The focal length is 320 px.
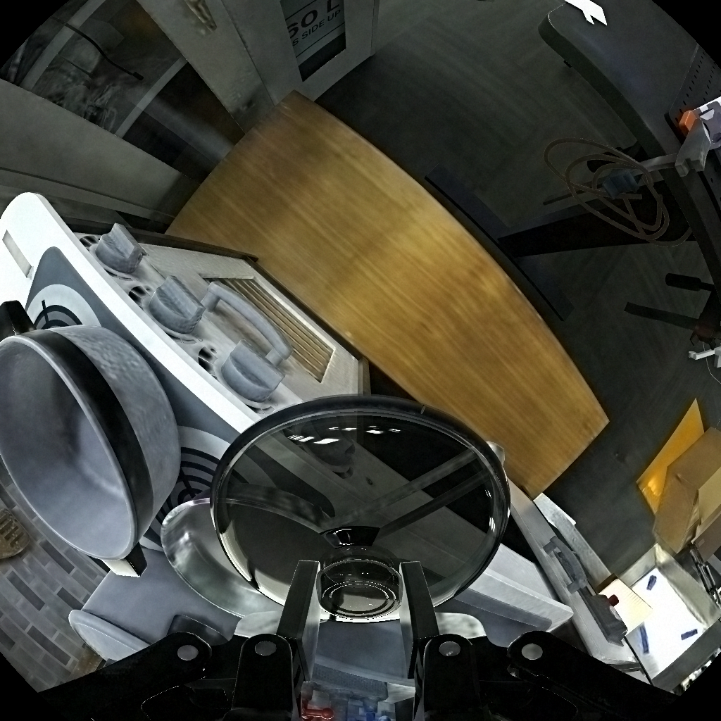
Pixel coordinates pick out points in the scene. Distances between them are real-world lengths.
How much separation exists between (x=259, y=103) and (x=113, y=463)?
0.918 meters

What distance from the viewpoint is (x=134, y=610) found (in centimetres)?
11.6

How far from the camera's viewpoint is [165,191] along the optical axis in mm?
617

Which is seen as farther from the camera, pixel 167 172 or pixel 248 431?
pixel 167 172

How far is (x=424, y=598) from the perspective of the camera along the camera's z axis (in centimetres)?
7.3

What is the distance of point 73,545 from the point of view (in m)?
0.108

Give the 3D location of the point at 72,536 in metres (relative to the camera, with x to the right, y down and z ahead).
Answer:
(-0.170, 0.104, 0.112)

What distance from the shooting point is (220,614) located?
15.6 centimetres

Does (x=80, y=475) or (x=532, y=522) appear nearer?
(x=80, y=475)

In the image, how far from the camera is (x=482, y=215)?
813mm

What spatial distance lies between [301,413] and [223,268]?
14.95 inches

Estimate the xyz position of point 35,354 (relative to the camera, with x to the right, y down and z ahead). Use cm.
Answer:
(-18.8, -0.3, 11.6)

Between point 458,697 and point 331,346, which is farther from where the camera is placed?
point 331,346

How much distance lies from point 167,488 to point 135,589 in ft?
0.303

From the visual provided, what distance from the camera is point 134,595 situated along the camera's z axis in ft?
0.416

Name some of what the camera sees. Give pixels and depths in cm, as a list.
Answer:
- dark pot lid [408, 499]: 8.9 cm
- grey pot [71, 380]: 8.6 cm
- hob knob [179, 300]: 18.8 cm

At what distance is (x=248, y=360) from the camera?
0.199m

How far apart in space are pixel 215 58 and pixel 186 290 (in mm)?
611
